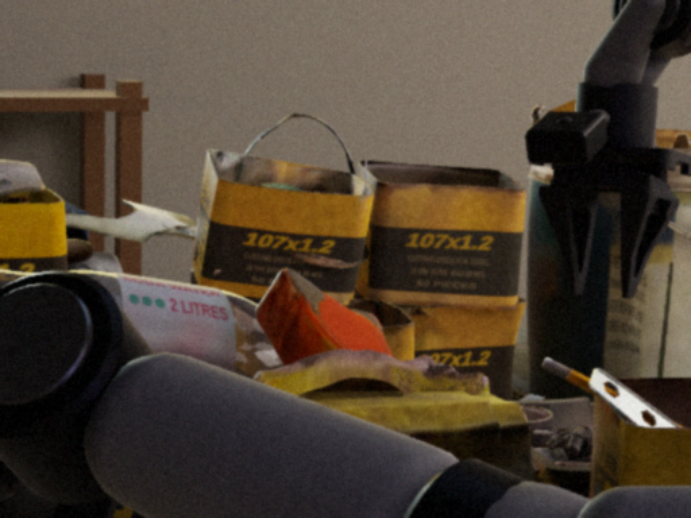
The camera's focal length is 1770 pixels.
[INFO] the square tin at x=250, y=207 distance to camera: 142.2 centimetres
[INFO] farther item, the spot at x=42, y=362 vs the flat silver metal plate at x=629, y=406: the flat silver metal plate at x=629, y=406
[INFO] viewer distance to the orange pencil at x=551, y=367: 110.9 centimetres
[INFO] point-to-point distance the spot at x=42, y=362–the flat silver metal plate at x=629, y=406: 57.8 centimetres
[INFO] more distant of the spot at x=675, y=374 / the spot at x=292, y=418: the spot at x=675, y=374
